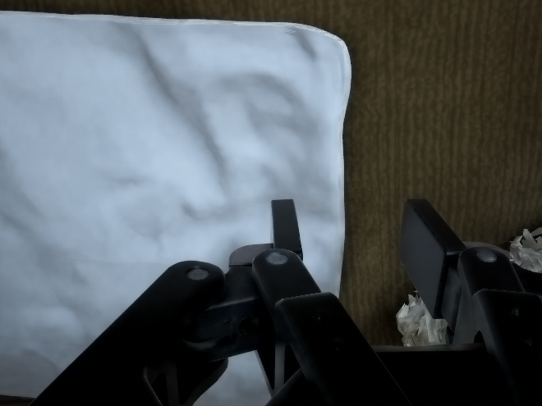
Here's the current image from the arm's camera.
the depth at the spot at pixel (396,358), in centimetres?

9.5

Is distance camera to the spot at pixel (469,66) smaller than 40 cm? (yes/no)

yes

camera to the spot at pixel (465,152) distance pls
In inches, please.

8.0

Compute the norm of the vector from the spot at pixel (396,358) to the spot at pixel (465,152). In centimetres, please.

13.0

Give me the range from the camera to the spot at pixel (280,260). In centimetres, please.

12.3

